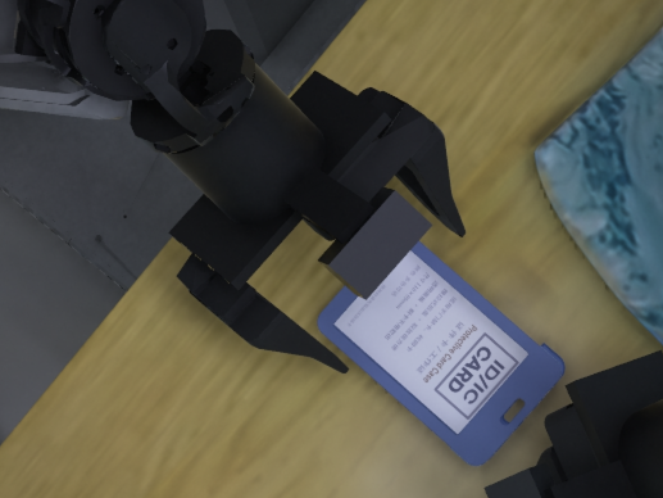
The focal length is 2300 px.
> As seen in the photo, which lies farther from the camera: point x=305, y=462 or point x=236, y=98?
point x=305, y=462
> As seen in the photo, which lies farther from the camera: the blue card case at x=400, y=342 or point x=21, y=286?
point x=21, y=286
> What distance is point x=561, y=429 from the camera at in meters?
approx. 1.039 meters
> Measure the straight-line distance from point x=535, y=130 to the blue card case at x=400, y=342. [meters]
approx. 0.127 meters
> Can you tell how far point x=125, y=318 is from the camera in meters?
approx. 1.156 meters
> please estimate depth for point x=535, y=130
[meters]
approx. 1.157 meters
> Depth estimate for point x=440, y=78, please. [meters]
approx. 1.164 meters
